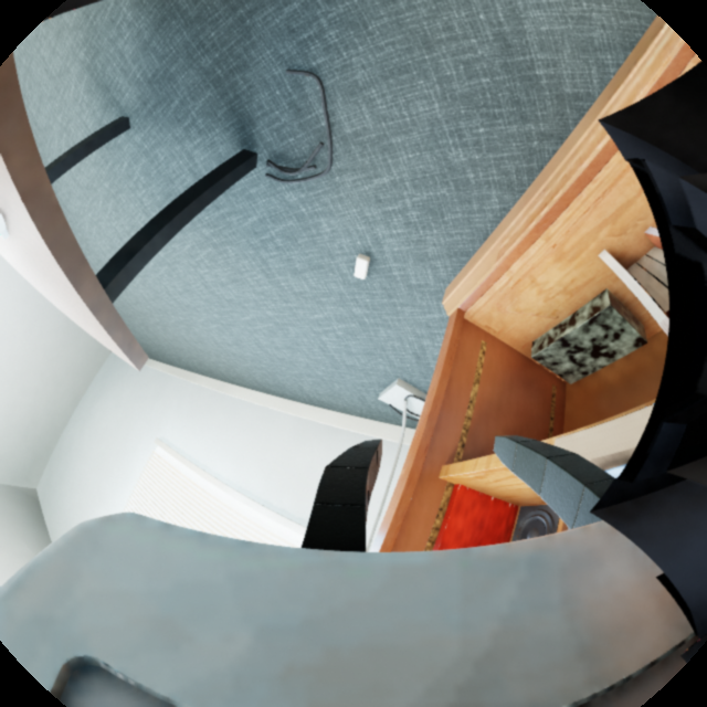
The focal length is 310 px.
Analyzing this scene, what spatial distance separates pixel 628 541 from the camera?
1.44 inches

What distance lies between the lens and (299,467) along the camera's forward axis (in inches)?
65.29

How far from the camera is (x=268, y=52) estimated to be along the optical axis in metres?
0.378

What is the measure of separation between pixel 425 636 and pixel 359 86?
62.8cm

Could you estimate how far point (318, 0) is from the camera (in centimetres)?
27.4

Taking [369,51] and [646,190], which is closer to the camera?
[646,190]

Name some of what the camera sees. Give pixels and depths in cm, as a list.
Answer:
- white book [646, 303]: 26.3 cm
- mottled gray-green book [605, 340]: 46.5 cm

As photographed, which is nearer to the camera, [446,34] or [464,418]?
[446,34]

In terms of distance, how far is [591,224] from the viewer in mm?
360

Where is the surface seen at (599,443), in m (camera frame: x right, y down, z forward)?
(0.188, 0.069, 0.181)

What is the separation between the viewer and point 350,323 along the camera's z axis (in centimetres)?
101.8

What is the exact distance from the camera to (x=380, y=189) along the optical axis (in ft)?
1.907

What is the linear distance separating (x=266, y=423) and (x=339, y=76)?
1.876m

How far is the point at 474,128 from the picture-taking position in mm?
403

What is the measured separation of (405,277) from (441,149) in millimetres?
348

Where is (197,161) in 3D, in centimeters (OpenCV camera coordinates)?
(-41.8, -51.3, 65.8)

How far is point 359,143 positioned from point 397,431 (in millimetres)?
1366

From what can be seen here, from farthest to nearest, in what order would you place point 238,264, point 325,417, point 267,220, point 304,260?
point 325,417 → point 238,264 → point 304,260 → point 267,220
